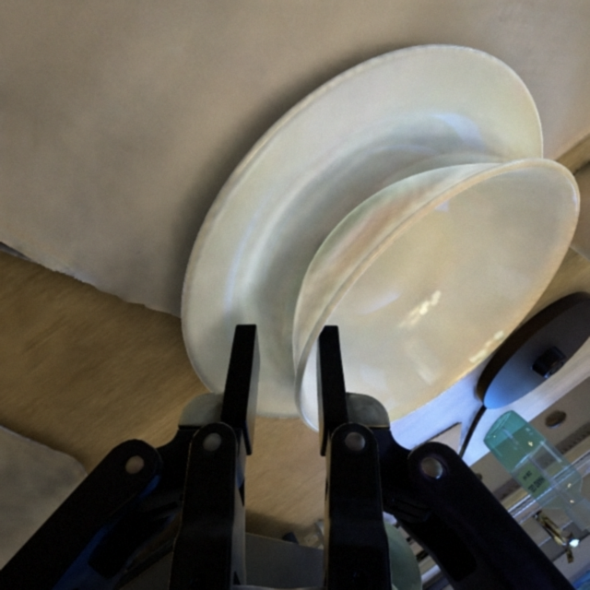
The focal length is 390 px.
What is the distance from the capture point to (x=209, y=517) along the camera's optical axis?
0.274 feet

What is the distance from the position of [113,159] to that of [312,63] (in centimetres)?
6.6

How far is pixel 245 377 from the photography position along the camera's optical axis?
115mm

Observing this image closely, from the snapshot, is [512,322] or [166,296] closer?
[166,296]

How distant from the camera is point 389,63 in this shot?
10.9cm

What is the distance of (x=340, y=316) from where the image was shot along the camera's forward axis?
19.4 centimetres

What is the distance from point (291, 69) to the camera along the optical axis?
0.12 m

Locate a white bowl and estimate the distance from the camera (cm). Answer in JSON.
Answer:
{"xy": [408, 275], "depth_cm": 19.9}

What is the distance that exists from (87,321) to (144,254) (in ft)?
0.11

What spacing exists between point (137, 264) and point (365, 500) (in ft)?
0.33

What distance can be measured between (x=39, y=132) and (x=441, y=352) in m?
0.20

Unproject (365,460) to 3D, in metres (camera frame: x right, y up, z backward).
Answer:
(0.017, -0.040, -0.094)

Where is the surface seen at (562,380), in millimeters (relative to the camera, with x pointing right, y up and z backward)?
(364, -116, -524)

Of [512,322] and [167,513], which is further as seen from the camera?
[512,322]

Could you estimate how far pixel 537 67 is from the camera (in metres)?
0.16

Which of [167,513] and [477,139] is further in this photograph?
[477,139]

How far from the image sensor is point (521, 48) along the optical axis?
151mm

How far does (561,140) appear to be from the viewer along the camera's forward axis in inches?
7.81
